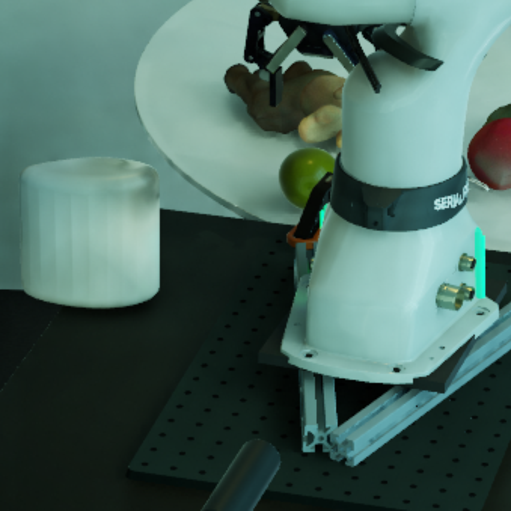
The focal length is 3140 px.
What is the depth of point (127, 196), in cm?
289.2
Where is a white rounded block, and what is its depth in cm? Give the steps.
Location: (86, 232)
Edge pixels: (88, 157), (88, 307)
Span in pixels = 307 - 157 = 150 px
Actual span ≈ 14.0 cm
Depth = focal length · actual span / span in pixels = 3140 · 14.0 / 150 = 293.1 cm
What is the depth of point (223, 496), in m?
2.428
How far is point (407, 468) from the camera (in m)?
2.680
